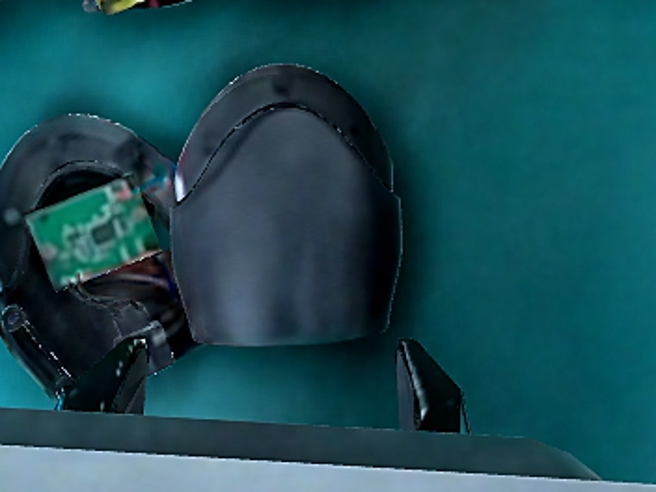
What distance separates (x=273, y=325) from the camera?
17.3 cm

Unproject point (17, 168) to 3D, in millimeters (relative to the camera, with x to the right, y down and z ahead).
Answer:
(-71, -18, 173)

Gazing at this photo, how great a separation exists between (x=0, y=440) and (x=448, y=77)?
0.165 m

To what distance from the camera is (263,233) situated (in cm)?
16.7

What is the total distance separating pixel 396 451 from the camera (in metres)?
0.038

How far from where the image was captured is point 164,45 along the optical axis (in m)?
0.183

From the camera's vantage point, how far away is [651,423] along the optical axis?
19.7 cm

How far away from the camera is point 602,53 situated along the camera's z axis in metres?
0.188

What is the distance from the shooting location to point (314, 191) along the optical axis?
0.166m

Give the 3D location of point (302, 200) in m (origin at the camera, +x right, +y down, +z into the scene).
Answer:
(-0.006, -0.010, 0.166)

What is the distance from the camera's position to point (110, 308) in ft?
0.580

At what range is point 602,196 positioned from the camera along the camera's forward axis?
0.628 feet

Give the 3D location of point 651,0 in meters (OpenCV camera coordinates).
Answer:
(0.078, -0.060, 0.188)

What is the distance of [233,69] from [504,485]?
0.169m
